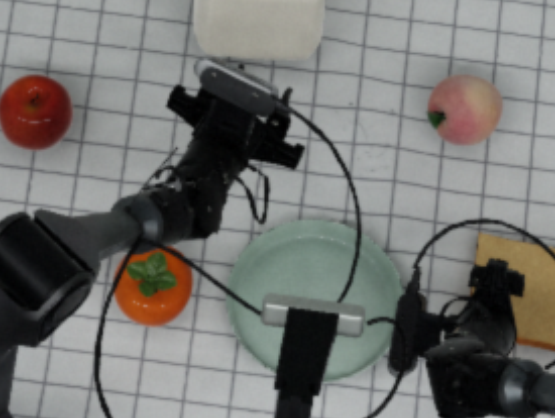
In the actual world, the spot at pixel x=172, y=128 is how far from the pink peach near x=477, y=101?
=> approximately 0.32m
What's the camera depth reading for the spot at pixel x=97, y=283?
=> approximately 3.69m
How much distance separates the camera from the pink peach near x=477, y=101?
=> approximately 3.73m
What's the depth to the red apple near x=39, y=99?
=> approximately 3.70m
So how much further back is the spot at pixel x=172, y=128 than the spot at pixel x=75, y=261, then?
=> approximately 0.50m
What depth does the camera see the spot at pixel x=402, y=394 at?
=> approximately 3.66m
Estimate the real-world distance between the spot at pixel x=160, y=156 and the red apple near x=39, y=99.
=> approximately 0.15m
